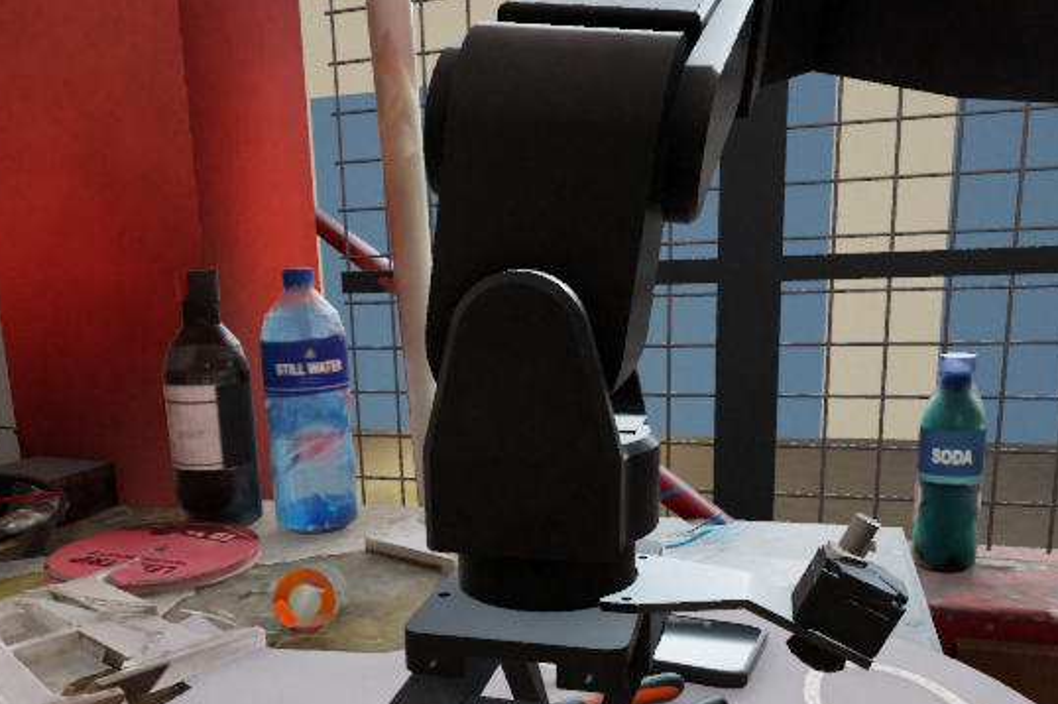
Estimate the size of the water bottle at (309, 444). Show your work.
Physical size ≈ 22.6 cm
Opposite edges: (299, 287), (316, 534)
Size in pixels = √((316 − 299)² + (534 − 287)²) = 248 px
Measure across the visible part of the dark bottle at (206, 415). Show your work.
Physical size ≈ 8.0 cm
Opposite edges: (167, 419), (253, 411)
Size in pixels = √((253 − 167)² + (419 − 411)²) = 86 px
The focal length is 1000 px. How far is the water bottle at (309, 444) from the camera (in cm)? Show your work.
Distance = focal length × physical size ÷ size in pixels = 1000 × 22.6 ÷ 248 = 91.1 cm
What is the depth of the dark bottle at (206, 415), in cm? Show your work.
Distance = focal length × physical size ÷ size in pixels = 1000 × 8.0 ÷ 86 = 93.0 cm
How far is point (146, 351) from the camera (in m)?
1.02
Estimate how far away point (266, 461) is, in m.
1.10
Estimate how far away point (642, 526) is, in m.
0.29
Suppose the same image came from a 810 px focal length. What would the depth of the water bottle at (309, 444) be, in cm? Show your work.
Distance = focal length × physical size ÷ size in pixels = 810 × 22.6 ÷ 248 = 73.8 cm
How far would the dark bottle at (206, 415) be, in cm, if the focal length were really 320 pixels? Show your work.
Distance = focal length × physical size ÷ size in pixels = 320 × 8.0 ÷ 86 = 29.8 cm
